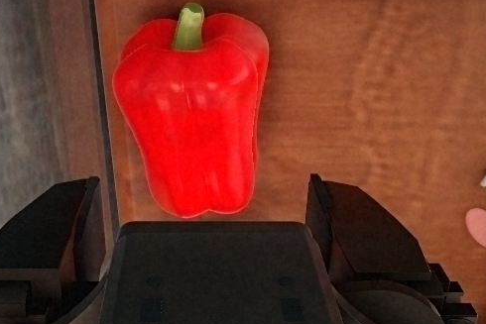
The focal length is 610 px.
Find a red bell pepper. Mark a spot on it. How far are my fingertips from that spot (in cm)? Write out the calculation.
Where the fingertips would meet: pixel (204, 206), depth ≈ 15.8 cm
Red bell pepper: pixel (219, 74), depth ≈ 16.8 cm
Ahead = object depth - fingertip depth = 16.8 - 15.8 = 1.0 cm
Right of the fingertips ≈ 0.4 cm
Down from the fingertips ≈ -3.6 cm
Distance = sqrt(ahead^2 + right^2 + down^2) = sqrt(1.0^2 + 0.4^2 + (-3.6)^2) = 3.8 cm
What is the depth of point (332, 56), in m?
0.20
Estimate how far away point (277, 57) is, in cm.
20.7
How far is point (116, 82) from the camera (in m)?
0.18
